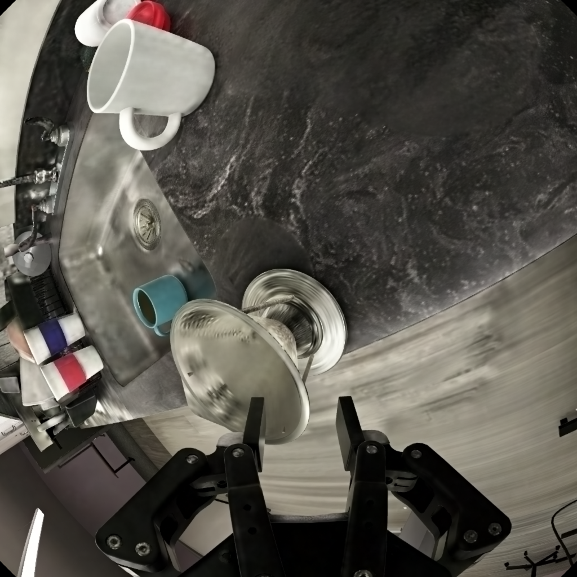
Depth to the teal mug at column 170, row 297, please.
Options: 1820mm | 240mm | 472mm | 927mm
472mm
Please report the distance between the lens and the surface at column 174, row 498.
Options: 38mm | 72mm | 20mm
72mm
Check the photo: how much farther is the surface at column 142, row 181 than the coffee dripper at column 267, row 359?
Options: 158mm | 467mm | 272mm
272mm
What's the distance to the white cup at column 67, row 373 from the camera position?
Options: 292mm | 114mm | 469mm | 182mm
469mm
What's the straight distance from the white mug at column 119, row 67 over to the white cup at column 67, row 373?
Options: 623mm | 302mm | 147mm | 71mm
623mm
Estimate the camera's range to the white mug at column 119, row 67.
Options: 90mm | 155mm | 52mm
155mm
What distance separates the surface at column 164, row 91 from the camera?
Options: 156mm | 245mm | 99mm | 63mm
156mm
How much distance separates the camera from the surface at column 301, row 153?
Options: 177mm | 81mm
177mm
